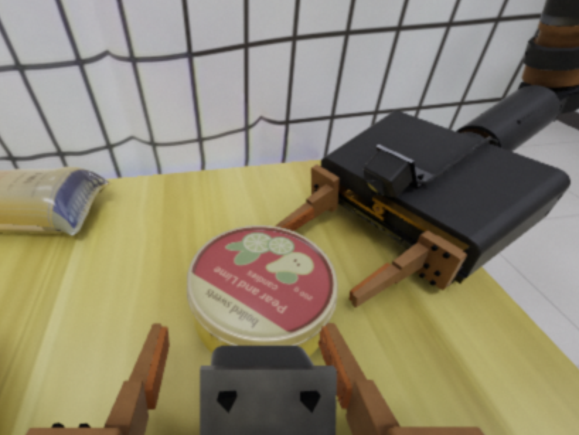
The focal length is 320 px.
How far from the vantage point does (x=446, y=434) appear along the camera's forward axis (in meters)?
0.097

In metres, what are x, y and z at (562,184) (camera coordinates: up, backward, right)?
(0.020, -0.251, 0.172)

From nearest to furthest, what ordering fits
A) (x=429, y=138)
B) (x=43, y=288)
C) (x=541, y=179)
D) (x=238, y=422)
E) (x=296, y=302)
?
(x=238, y=422), (x=296, y=302), (x=43, y=288), (x=541, y=179), (x=429, y=138)

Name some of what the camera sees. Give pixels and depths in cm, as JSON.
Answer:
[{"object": "tin lid", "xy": [283, 285], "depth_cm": 19.9}, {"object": "long food package", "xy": [53, 204], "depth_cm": 24.0}]

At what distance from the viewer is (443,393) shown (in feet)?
0.654

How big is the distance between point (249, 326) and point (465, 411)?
12.9 centimetres

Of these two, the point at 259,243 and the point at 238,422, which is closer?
the point at 238,422

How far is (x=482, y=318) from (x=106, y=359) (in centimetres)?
25.6

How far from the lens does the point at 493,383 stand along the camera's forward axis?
0.209 meters

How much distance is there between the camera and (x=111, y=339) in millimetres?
192

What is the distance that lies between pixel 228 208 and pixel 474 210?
19.7 centimetres

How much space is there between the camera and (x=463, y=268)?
0.239 meters

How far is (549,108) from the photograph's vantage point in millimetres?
323

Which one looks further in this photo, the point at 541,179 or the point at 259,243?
the point at 541,179

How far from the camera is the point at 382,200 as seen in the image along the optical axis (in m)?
0.257

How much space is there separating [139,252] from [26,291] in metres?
0.093

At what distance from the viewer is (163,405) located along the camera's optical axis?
0.547ft

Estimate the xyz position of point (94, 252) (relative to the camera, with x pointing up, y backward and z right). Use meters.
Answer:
(-0.031, -0.250, -0.174)
